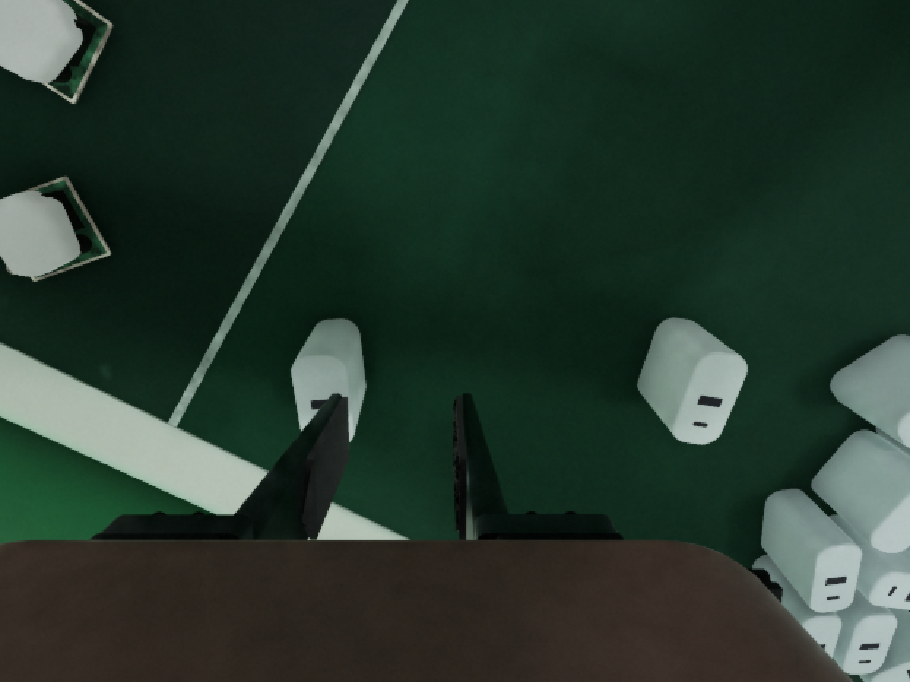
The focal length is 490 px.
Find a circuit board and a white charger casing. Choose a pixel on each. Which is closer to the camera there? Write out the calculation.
Circuit board: pixel (48, 41), depth ≈ 18.4 cm
White charger casing: pixel (690, 377), depth ≈ 21.8 cm
Depths: 18.4 < 21.8
Answer: circuit board
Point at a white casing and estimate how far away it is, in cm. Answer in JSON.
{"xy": [894, 396], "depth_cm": 23.5}
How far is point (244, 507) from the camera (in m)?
0.110
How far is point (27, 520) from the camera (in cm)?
28.2
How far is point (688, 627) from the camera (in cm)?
6.3
